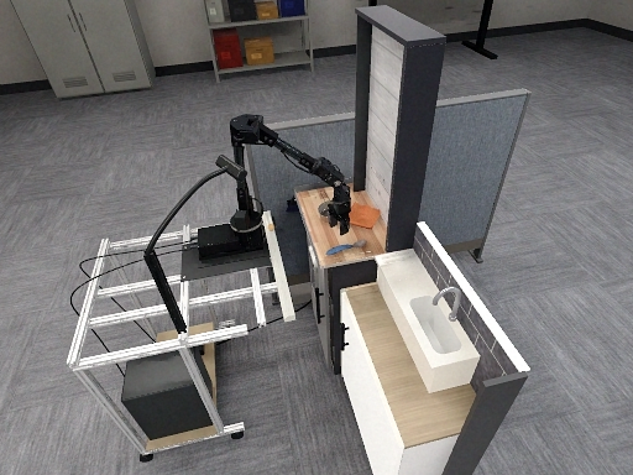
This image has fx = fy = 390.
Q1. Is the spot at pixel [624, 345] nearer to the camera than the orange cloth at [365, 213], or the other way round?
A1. The orange cloth at [365, 213]

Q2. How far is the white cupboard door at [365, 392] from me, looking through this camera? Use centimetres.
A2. Around 111 cm

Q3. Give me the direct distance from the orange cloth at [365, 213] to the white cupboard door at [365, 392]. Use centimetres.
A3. Around 54 cm

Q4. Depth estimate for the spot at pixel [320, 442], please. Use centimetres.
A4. Around 133 cm

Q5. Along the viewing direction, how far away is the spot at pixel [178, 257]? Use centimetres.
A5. Around 207 cm

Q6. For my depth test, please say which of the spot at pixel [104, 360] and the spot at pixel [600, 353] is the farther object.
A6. The spot at pixel [600, 353]

